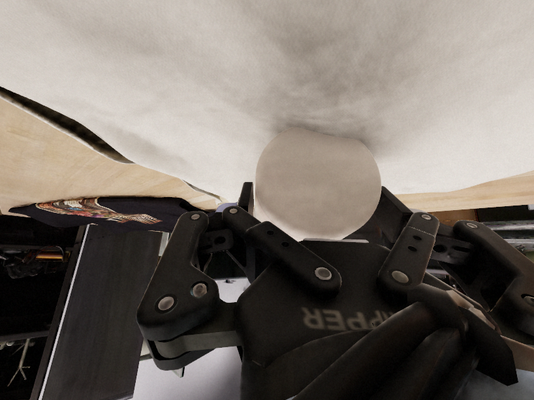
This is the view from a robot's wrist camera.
### What distance lies between pixel <392, 180> and the tips of the gripper? [centimeters]
13.0 centimetres.

